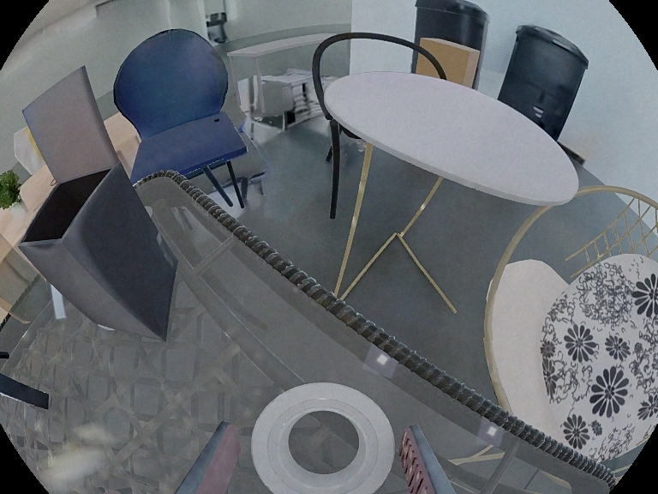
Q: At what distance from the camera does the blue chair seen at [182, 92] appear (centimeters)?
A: 70 centimeters.
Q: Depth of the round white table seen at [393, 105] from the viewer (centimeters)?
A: I'd say 36 centimeters.
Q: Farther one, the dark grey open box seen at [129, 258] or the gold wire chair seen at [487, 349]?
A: The gold wire chair lies farther out.
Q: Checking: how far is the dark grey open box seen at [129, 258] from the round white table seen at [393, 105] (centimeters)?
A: Straight line: 40 centimeters.
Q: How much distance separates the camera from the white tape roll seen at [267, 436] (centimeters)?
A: Close to 10 centimeters.
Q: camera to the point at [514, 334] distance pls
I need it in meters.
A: Estimated at 0.36 meters.
